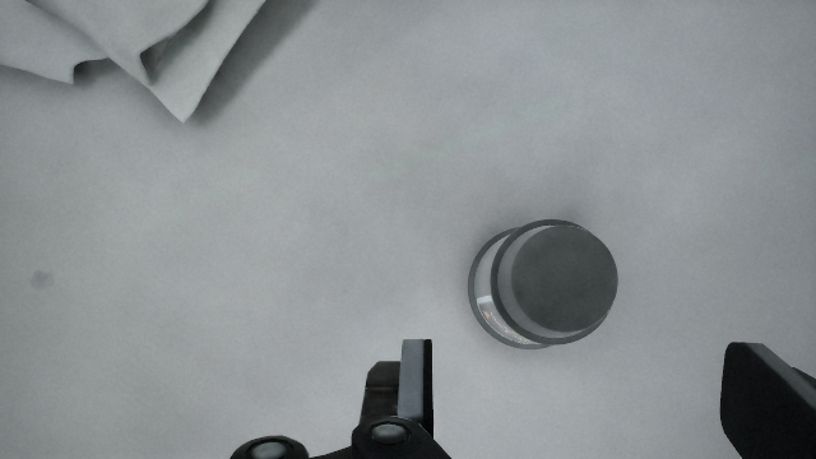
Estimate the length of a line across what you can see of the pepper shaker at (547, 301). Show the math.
Actual size ≈ 3.6 cm
Endpoints: (525, 225), (560, 344)
Size in pixels = sqrt((560 - 525)^2 + (344 - 225)^2) = 124 px
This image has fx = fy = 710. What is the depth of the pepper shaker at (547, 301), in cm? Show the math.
Depth = focal length * actual size / size in pixels = 710 * 3.6 / 124 = 20.6 cm
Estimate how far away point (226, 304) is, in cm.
26.1
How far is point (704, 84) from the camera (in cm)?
26.7
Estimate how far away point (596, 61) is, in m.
0.27
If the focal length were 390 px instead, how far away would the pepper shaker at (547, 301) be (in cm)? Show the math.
Depth = focal length * actual size / size in pixels = 390 * 3.6 / 124 = 11.3 cm
